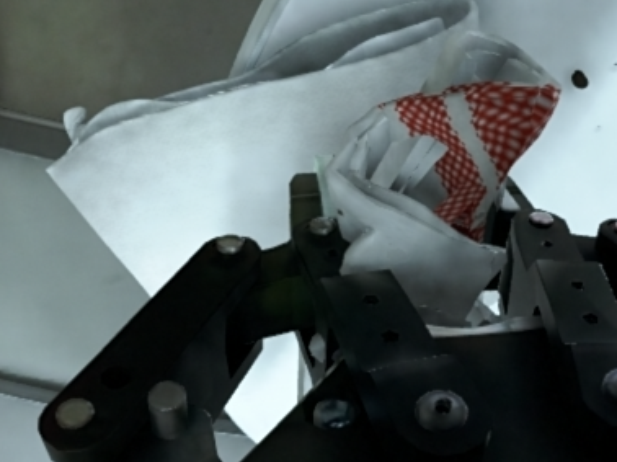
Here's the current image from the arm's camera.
[request] In this photo, does the tea towel seen at [428, 157] lie less than 19 cm from the point the shot was taken from?
[reply] yep
[request] Range to pixel [265, 190]?
[reply] 23 cm
[request] I need to know which of pixel [80, 271] and pixel [222, 134] is farther from the camera.
[reply] pixel [80, 271]
[request] Pixel [4, 121] further away than pixel [510, 418]?
[reply] yep
[request] Could you tell me how far apart pixel [265, 190] and the tea towel seen at [428, 157] really are?
[reply] 12 cm
[request] Estimate how far from the lens pixel [322, 57] is.
[reply] 21 cm
